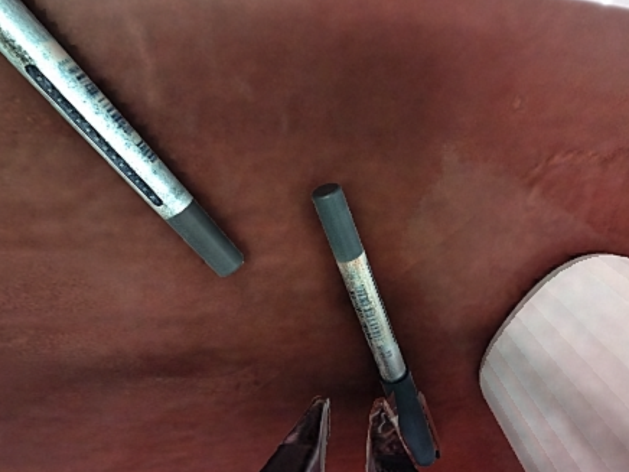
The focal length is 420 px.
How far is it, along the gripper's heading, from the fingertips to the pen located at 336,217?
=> Approximately 3.3 cm.
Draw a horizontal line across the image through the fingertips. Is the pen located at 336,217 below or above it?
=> Above.
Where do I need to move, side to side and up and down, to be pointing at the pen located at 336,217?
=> Left: 0.5 cm, up: 4.1 cm.
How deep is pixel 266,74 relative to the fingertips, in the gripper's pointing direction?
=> Approximately 3.5 cm.
